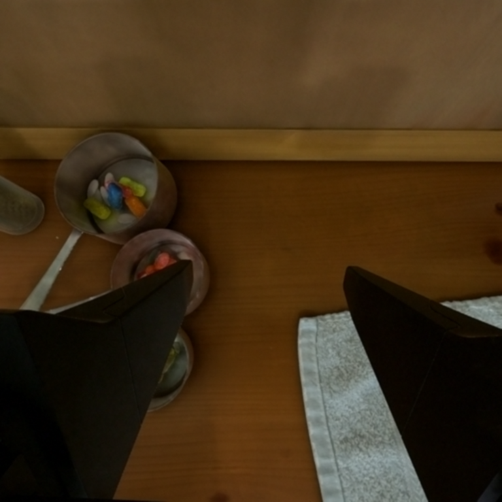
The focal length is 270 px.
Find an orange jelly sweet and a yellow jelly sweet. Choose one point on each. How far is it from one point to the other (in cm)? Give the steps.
Orange jelly sweet: at (138, 208), depth ≈ 23.5 cm
Yellow jelly sweet: at (97, 209), depth ≈ 23.6 cm
Gap in the image plane ≈ 3.7 cm
Depth gap = 23.6 − 23.5 = 0.1 cm
Total distance = √(gap in the image plane² + depth gap²) = √(3.7² + 0.1²) = 3.7 cm
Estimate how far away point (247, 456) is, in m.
0.20
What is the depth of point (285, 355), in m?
0.22
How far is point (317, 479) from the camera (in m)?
0.20
